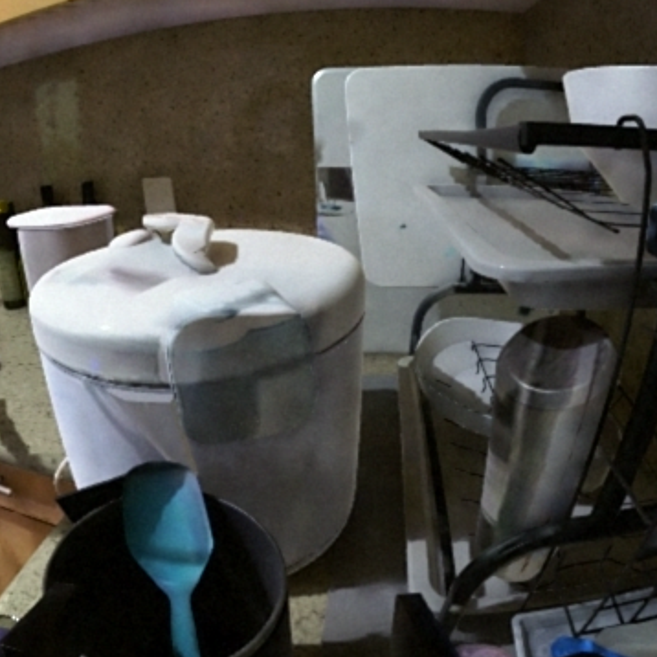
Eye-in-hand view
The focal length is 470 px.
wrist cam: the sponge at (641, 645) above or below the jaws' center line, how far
Down: 7.0cm.
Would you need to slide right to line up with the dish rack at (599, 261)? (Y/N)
Y.
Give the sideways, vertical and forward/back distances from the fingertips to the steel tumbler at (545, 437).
Right: 12.7cm, up: 3.6cm and forward: 4.9cm.
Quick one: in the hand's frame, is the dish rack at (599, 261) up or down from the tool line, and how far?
Up: 11.0cm.
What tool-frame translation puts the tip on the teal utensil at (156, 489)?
Left: 4.4cm, up: 0.9cm and forward: 8.8cm.
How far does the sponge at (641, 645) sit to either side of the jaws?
Right: 18.0cm.
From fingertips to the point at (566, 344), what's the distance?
Around 17.5cm.
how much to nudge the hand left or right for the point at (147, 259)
Left: 7.8cm.
